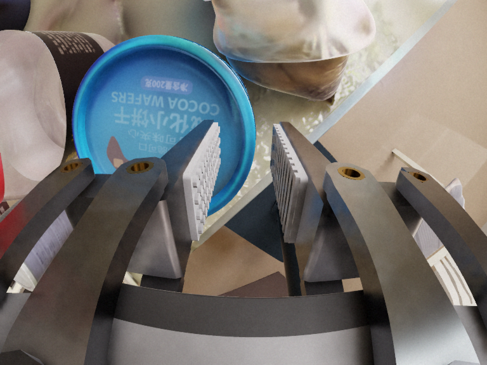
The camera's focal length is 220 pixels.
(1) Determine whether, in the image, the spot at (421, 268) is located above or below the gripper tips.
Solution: below
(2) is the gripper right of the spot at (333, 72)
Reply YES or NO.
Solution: NO
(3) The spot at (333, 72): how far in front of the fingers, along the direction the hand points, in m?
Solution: around 0.073 m
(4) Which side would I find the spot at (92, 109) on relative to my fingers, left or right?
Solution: left
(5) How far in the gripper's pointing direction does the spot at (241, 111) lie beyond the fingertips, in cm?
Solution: around 1.1 cm
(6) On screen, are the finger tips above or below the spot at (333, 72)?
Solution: below
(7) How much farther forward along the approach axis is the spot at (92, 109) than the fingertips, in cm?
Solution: around 1.8 cm
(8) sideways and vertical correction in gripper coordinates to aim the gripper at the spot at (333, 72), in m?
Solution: 0.066 m right, 0.037 m up
